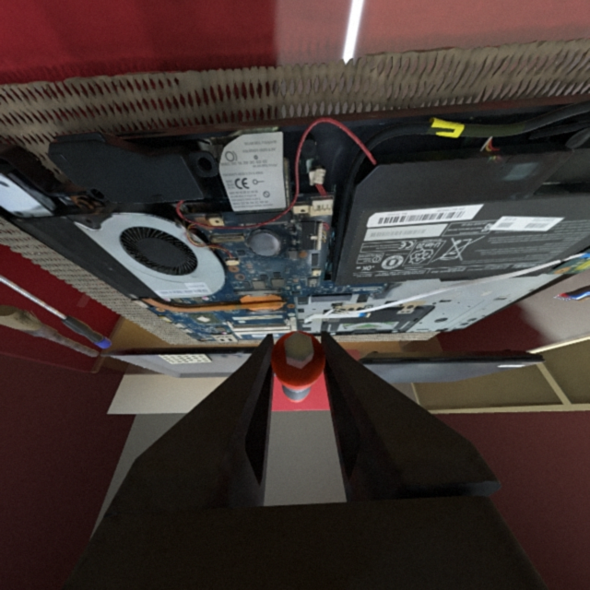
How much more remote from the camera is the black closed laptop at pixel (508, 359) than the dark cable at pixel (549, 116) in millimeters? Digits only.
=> 279
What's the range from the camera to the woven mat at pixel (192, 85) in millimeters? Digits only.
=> 71
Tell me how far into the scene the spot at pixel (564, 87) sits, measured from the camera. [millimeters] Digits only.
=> 73
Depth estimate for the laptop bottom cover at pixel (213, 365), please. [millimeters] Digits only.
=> 446
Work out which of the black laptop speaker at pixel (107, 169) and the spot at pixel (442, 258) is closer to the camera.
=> black laptop speaker at pixel (107, 169)
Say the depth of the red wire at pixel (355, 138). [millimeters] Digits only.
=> 71
